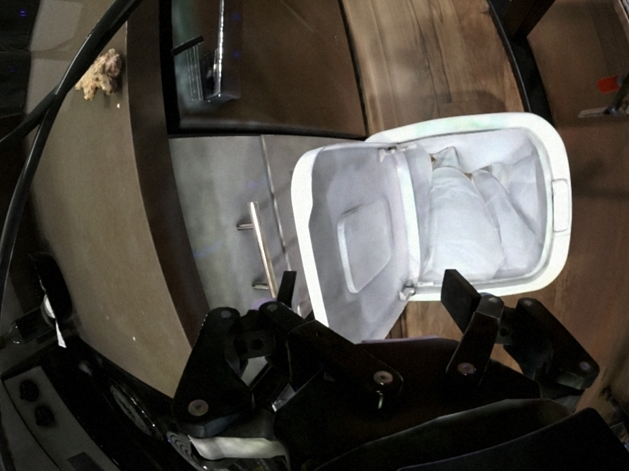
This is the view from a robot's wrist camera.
[request] does the gripper need to shift left to line up with the surface at column 248, row 459
Answer yes or no.
[reply] Yes
[request] The surface at column 158, row 25: lateral and vertical shift needed to align the TCP? I need it in inches.
[reply] Left 7.3 in; up 8.3 in
[request] how about the surface at column 248, row 459, up or down from the gripper's centerline in the gripper cam?
[reply] Down
[request] By how much should the gripper move forward to bring its tips level with the surface at column 158, row 25? I need it in inches.
[reply] Approx. 3.4 in
